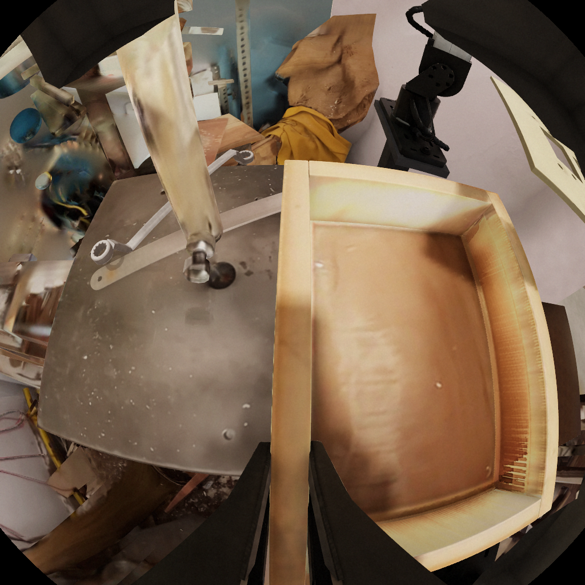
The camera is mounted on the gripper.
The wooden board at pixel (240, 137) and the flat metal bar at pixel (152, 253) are forty centimetres apart.
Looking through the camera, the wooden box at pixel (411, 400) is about twelve centimetres away.
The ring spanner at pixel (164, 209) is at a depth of twenty-three centimetres.
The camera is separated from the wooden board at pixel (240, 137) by forty-eight centimetres.
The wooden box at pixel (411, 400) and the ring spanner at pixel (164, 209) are twenty-seven centimetres apart.
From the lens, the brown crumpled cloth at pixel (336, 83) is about fifty-nine centimetres away.
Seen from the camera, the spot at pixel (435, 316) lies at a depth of fourteen centimetres.
